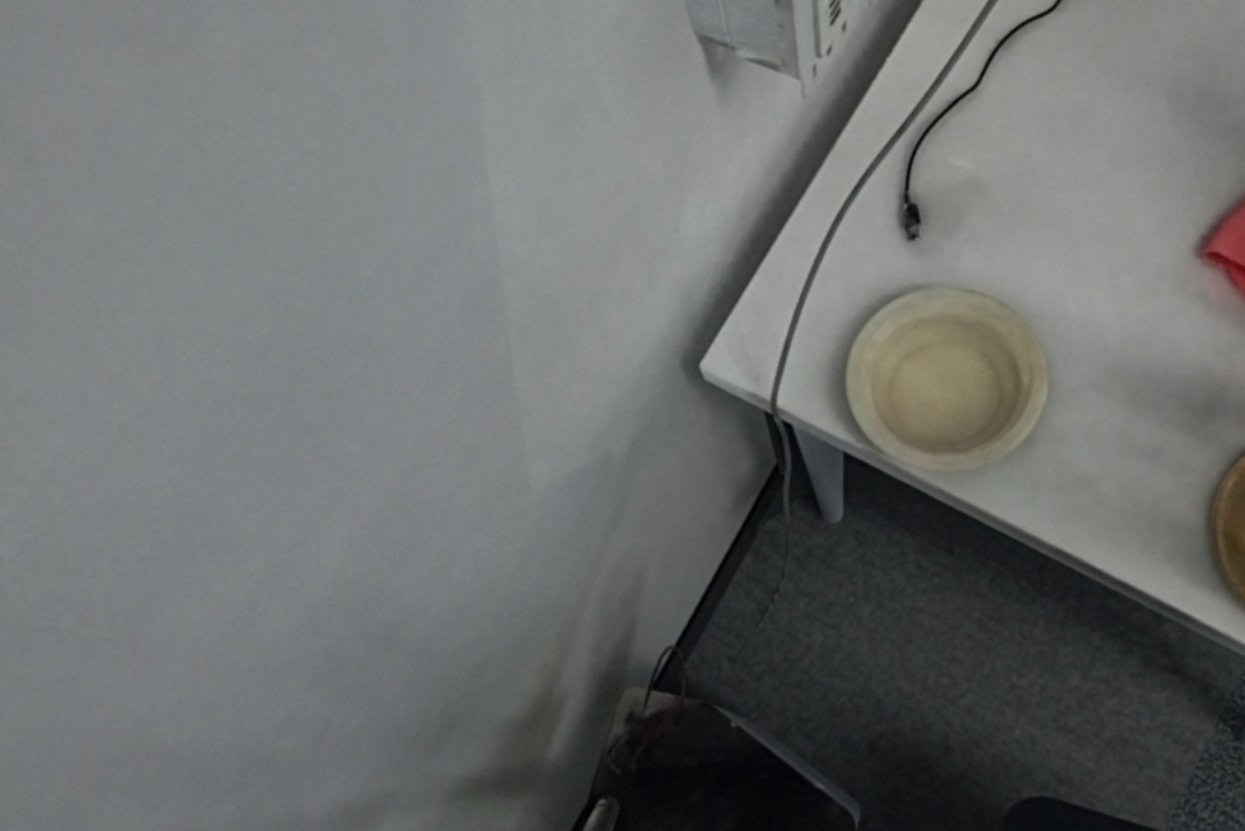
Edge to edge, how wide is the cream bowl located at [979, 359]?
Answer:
Just about 15.9 centimetres.
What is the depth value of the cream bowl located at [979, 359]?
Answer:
90.0 centimetres.
